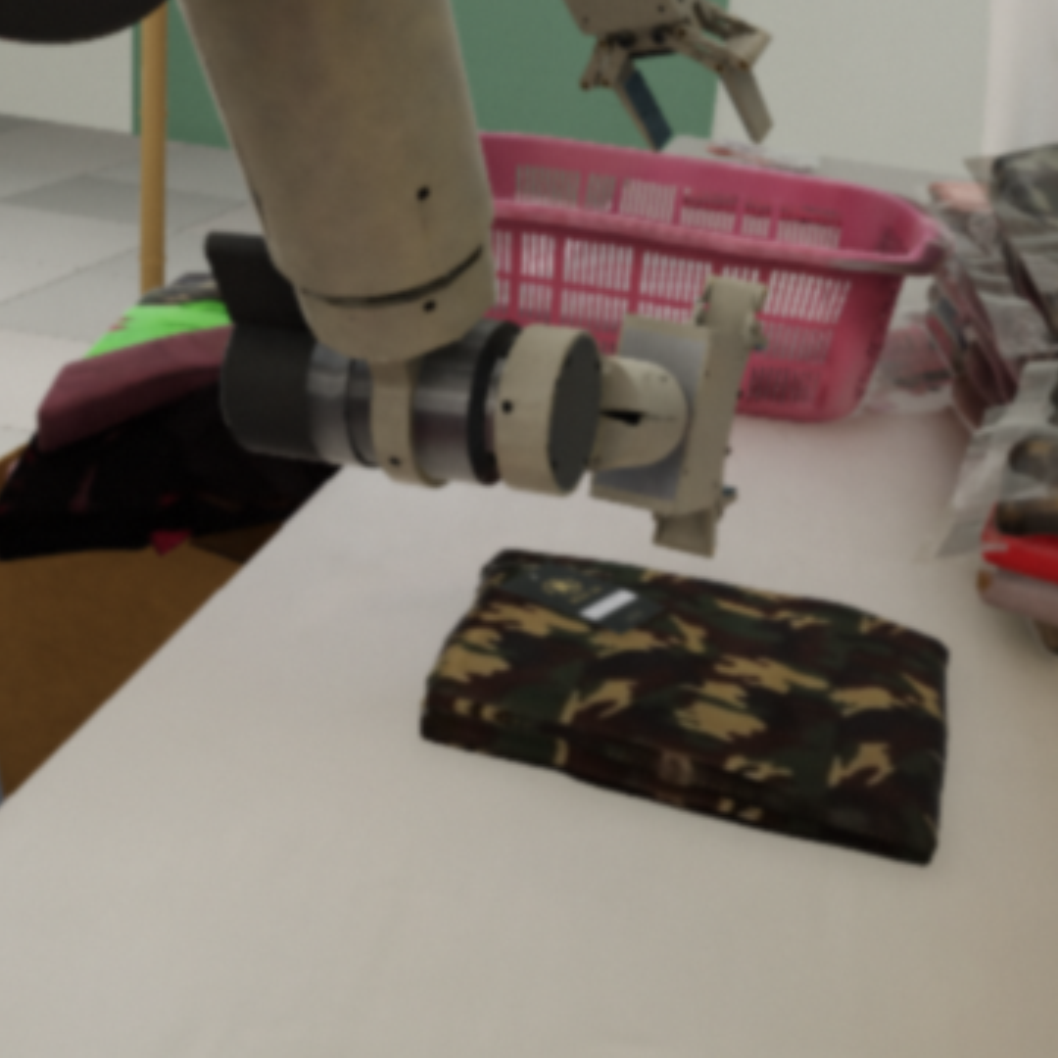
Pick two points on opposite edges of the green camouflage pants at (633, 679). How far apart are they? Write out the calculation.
True size: about 27.7 cm
Edges: (444, 637), (946, 749)
Size in pixels = sqrt((946 - 444)^2 + (749 - 637)^2) = 514 px
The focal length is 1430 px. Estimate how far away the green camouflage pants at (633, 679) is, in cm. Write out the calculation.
Distance from the camera = focal length * true size / size in pixels = 1430 * 27.7 / 514 = 77.1 cm
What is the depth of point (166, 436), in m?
1.094
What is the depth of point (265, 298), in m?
0.469
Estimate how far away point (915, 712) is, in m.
0.788
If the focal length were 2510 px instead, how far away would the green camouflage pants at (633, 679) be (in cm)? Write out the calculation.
Distance from the camera = focal length * true size / size in pixels = 2510 * 27.7 / 514 = 135.3 cm
